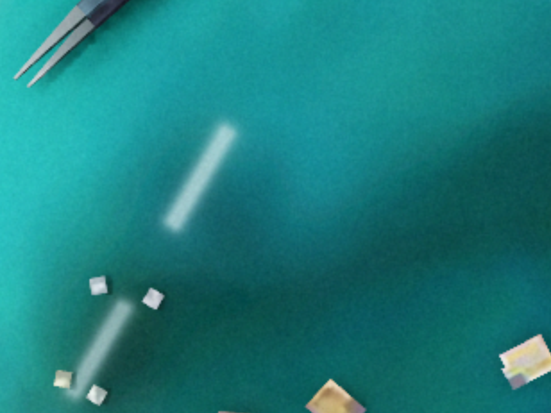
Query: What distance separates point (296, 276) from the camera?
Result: 0.158 m
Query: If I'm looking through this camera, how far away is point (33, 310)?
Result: 0.155 m
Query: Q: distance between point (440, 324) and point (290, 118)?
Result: 0.074 m
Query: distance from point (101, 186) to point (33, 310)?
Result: 0.042 m
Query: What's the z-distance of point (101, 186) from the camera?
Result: 0.156 m
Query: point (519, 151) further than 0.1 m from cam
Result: Yep
